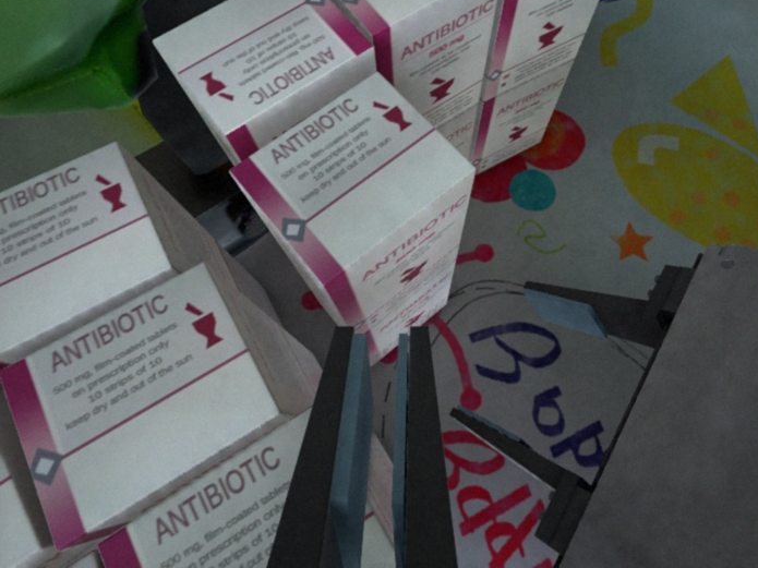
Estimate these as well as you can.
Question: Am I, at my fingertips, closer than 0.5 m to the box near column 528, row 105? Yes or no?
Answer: Yes

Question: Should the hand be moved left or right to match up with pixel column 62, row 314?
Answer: Left

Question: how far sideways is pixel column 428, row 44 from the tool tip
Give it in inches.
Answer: 0.5 in right

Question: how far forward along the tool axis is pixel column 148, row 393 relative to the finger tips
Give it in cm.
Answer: Approx. 1.7 cm

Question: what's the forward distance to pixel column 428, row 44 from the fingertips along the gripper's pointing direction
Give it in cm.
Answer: Approx. 16.0 cm

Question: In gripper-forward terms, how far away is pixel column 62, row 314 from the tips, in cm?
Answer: Approx. 3.7 cm

